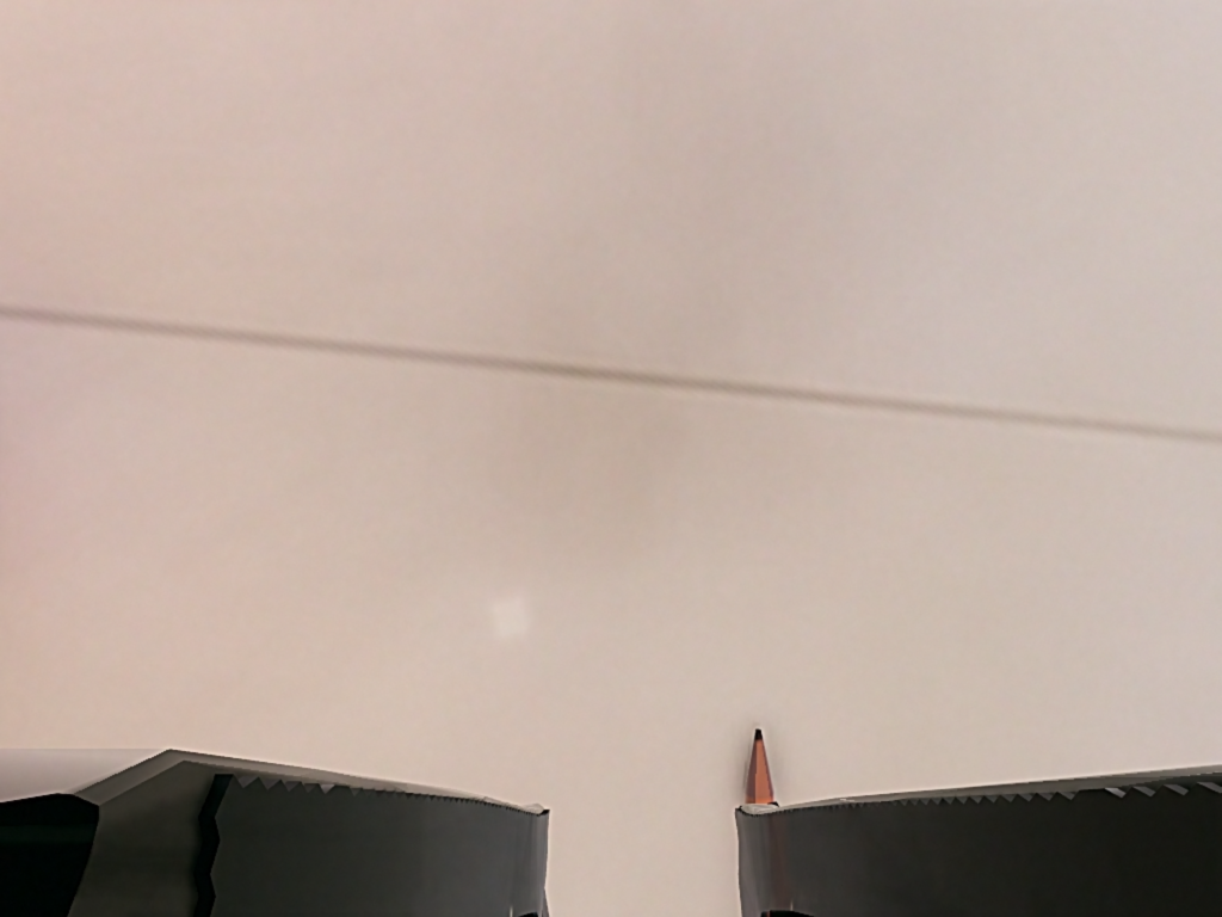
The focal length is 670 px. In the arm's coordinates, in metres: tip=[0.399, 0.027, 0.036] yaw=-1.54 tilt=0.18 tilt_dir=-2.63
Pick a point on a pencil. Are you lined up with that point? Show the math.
Pencil: at (760, 773)
Where the gripper would land: (592, 627)
Gap right in the image ≈ 0.045 m
Gap up in the image ≈ -0.039 m
Image right, in the arm's axes = (cos(yaw), sin(yaw)) = (cos(-1.54), sin(-1.54)) = (0.031, -1.000)
Image up, in the arm's axes = (-sin(yaw), cos(yaw)) = (1.000, 0.031)
Move = gap right × image right + gap up × image up = 0.045 × (0.031, -1.000) + (-0.039) × (1.000, 0.031) = (-0.038, -0.046) m
Goal = tip + move = (0.399, 0.027) + (-0.038, -0.046) = (0.361, -0.019) m
Length of the move = √((-0.038)² + (-0.046)²) = 0.060 m
Lined up (within 0.02 m)? 0.060 ≥ 0.02, so no
